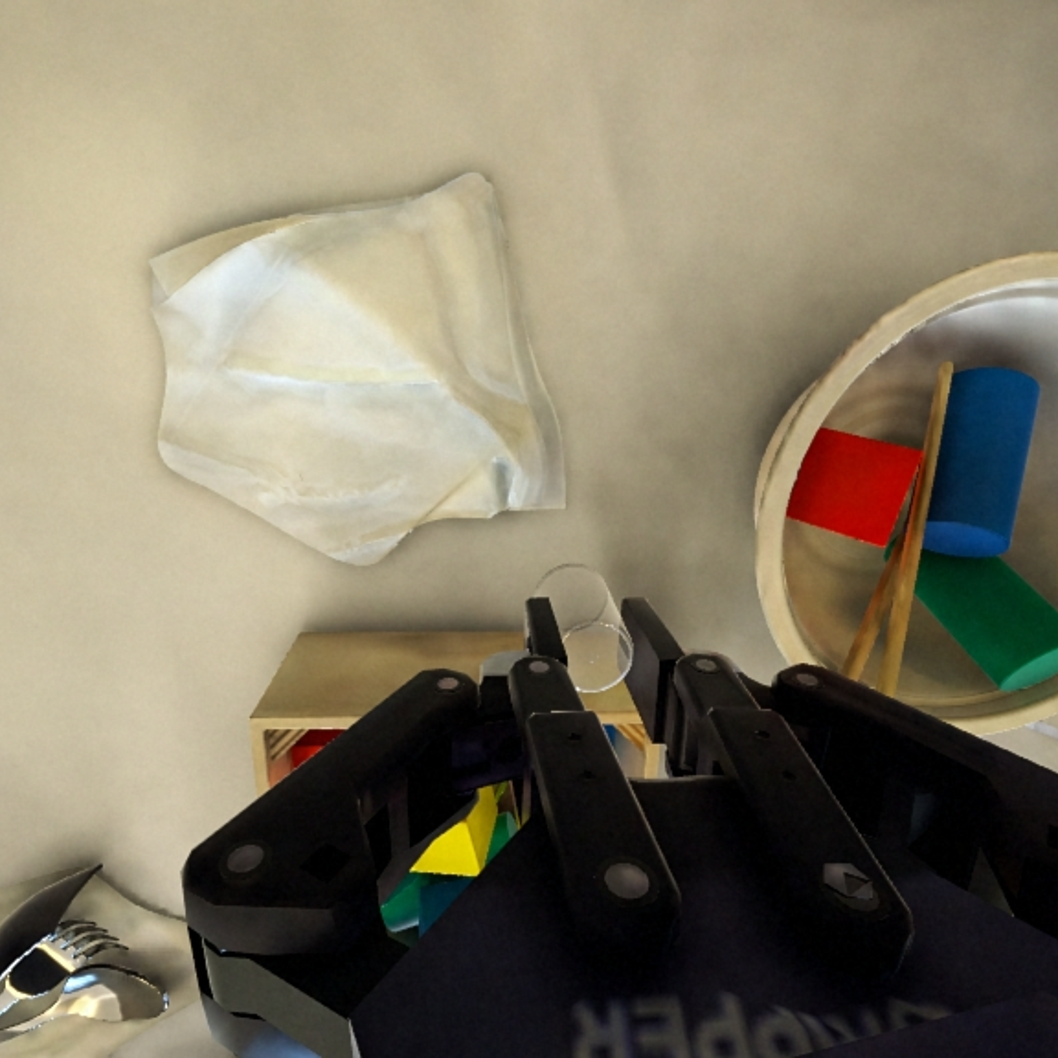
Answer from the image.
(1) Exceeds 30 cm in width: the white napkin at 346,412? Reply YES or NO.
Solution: NO
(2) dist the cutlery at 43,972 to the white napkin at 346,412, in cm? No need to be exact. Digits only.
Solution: 29
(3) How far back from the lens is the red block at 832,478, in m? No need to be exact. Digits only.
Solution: 0.18
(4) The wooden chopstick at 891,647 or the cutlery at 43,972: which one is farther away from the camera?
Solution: cutlery
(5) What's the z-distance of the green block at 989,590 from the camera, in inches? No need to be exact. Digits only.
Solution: 8
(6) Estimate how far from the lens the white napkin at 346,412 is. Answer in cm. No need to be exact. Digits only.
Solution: 22
